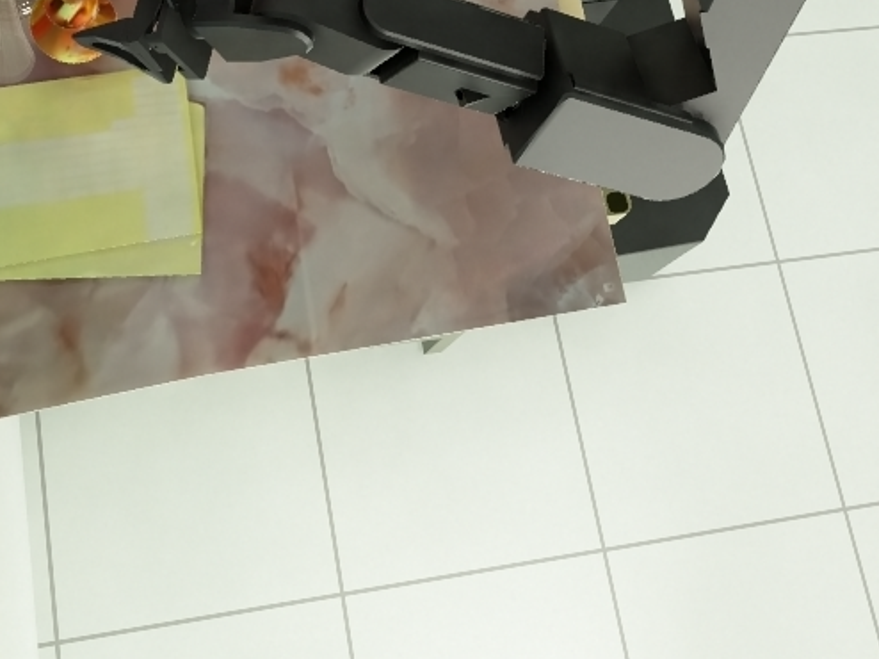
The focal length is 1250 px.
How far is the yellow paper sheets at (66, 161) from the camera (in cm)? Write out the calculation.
Physical span ≈ 17.2 cm
Edge pixels: (55, 80), (79, 252)
Span in pixels = sqrt((79 - 55)^2 + (252 - 80)^2) = 174 px
Distance = focal length * physical span / span in pixels = 1250 * 17.2 / 174 = 123.6 cm
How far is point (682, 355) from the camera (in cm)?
197.9
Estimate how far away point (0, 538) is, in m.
1.368
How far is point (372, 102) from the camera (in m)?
1.245
